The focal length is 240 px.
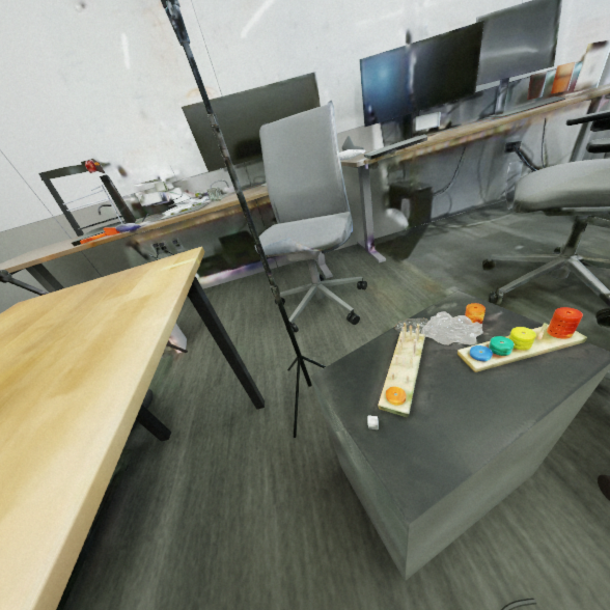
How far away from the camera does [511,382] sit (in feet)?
1.441

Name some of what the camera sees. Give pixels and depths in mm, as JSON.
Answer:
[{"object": "wooden pegboard", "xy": [411, 356], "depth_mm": 525}, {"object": "stacking board", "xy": [542, 339], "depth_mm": 482}, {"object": "crumpled clear bag", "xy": [459, 326], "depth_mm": 530}]

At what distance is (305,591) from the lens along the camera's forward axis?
1.991ft

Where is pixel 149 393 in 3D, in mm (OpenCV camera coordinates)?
(-836, 480, 1276)

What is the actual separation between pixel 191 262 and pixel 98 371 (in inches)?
15.03

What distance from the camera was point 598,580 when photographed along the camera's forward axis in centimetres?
52.6

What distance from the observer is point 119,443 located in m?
0.245

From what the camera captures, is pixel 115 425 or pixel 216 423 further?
pixel 216 423

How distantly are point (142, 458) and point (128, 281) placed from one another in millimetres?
864

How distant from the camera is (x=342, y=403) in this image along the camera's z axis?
48.7cm

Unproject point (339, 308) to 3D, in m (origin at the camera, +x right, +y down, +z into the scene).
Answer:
(0.232, 0.028, 1.621)

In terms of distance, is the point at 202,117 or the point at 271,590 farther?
the point at 202,117

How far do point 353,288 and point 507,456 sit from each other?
143.6 centimetres

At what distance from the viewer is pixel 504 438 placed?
14.58 inches

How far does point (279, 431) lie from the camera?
0.996m

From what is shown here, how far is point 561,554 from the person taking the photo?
0.568 metres

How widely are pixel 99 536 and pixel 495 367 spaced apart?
4.437 ft

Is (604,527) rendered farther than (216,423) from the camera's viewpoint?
No
